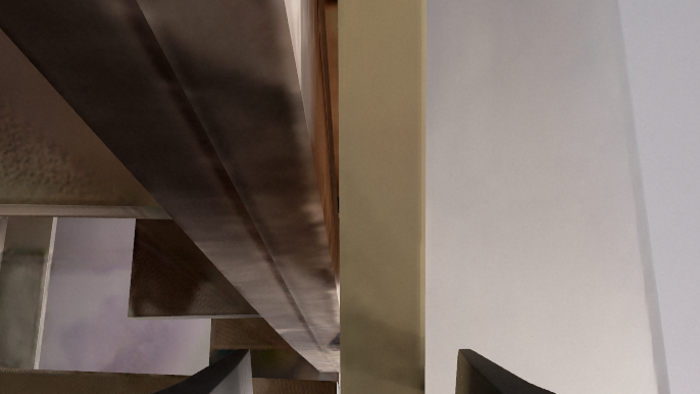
What's the image-vertical offset of the surface at (x=412, y=128) from the gripper's line in the wrist camera?
1. down by 5 centimetres
2. up by 5 centimetres
-> 2.
What's the image-vertical offset of the surface at (x=221, y=169) from the gripper's line in the wrist camera?
1. up by 4 centimetres
2. down by 4 centimetres
-> 1.
Would the surface at (x=221, y=169) remain out ahead of the end effector after it moves 1.1 centimetres forward?
1. Yes
2. No
-> 1.
Is it a move to the right to line the TCP up with the surface at (x=412, y=128)?
1. No
2. Yes
-> 2.
